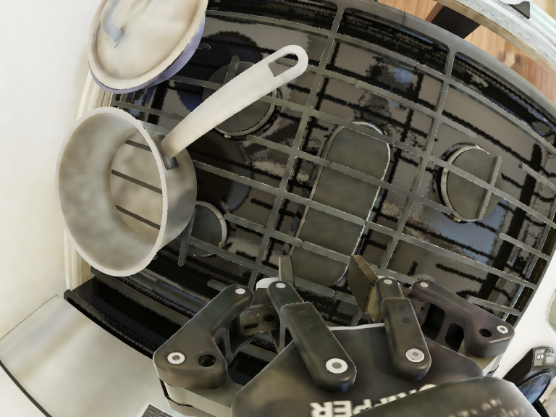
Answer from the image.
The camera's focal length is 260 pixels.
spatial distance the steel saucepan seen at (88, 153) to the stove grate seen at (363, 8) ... 40.2cm.
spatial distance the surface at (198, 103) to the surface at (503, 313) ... 62.4cm.
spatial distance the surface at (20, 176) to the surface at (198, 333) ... 42.8cm.
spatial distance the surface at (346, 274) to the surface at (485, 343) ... 31.9cm.
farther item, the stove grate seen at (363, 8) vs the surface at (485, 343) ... The stove grate seen at (363, 8).
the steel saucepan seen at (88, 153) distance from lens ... 29.1cm.
